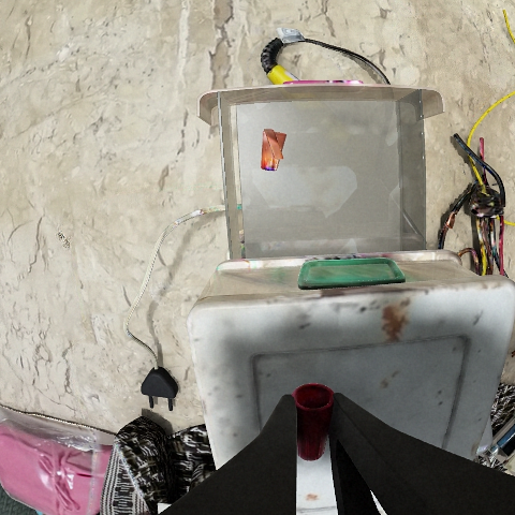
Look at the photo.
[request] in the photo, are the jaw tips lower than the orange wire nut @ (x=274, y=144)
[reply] yes
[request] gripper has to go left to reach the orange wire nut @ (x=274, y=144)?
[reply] yes
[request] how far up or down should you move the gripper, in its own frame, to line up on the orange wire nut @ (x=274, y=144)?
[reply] 0.084 m up
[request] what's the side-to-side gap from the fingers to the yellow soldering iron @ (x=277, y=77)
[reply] 0.010 m left
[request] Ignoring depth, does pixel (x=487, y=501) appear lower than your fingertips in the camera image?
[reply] yes
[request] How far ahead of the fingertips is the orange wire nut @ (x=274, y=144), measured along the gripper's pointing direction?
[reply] approximately 0.105 m
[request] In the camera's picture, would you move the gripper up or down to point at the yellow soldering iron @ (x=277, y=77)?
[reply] up
